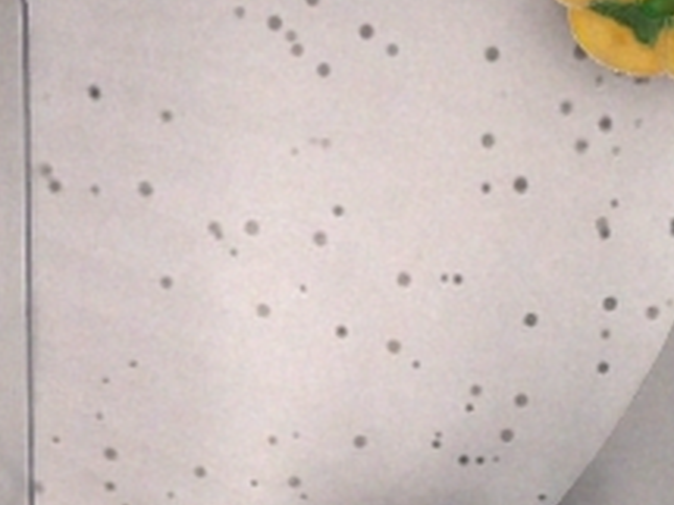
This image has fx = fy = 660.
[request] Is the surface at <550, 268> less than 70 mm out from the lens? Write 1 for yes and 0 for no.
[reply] 0
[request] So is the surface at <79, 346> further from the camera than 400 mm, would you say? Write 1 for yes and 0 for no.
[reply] 0
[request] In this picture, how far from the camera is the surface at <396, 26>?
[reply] Measured from the camera, the surface at <396, 26> is 161 mm away.
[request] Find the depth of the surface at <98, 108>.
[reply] The surface at <98, 108> appears at a camera distance of 168 mm.
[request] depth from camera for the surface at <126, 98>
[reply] The image puts the surface at <126, 98> at a depth of 167 mm.
